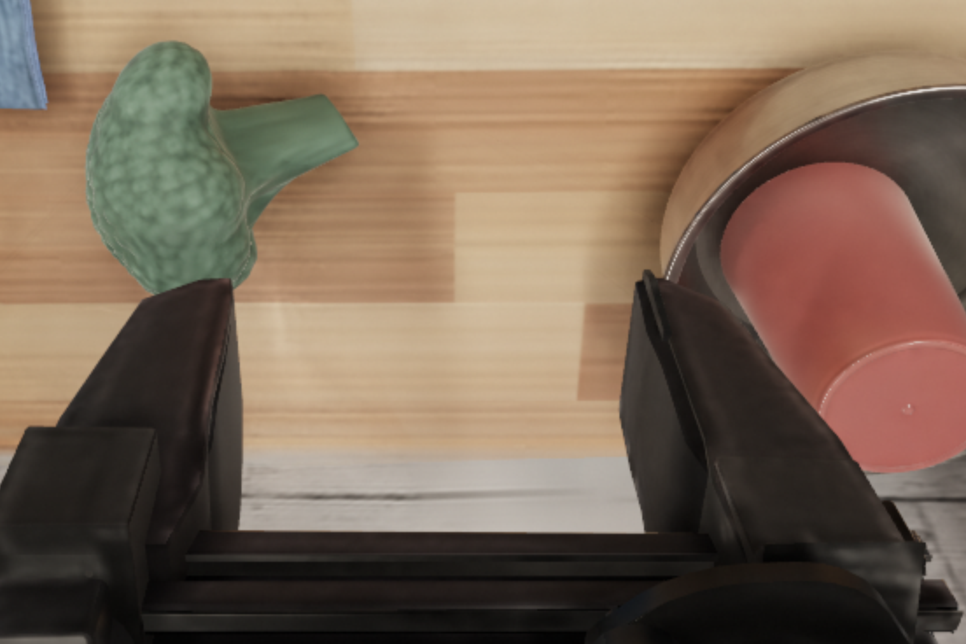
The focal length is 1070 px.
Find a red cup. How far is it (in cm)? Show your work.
Pixel: (823, 294)
Edge pixels: (782, 173), (934, 465)
Size in pixels = √((934 - 782)² + (465 - 173)²) = 329 px
Actual size ≈ 6.3 cm
Distance = focal length × actual size / size in pixels = 1070 × 6.3 / 329 = 20.5 cm
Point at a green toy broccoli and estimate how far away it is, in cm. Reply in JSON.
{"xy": [217, 168], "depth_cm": 18.6}
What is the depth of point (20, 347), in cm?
26.2
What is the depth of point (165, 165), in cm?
18.4
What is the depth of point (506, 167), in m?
0.232
